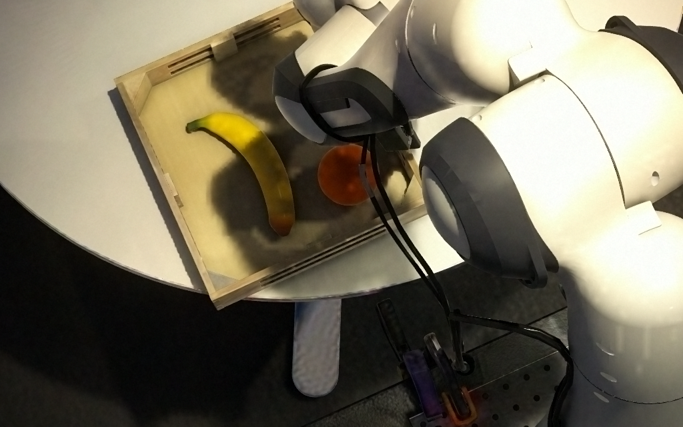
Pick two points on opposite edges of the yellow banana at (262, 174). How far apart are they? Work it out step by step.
True size ~ 15.8 cm
Edge pixels: (211, 114), (294, 211)
Size in pixels = sqrt((294 - 211)**2 + (211 - 114)**2) = 128 px
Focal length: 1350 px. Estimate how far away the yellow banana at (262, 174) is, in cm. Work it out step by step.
Distance from the camera = focal length * true size / size in pixels = 1350 * 15.8 / 128 = 166.6 cm
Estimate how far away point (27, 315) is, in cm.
235.3
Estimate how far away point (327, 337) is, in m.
2.296
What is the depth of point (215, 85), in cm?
165.5
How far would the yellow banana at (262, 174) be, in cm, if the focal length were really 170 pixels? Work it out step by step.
Distance from the camera = focal length * true size / size in pixels = 170 * 15.8 / 128 = 21.0 cm
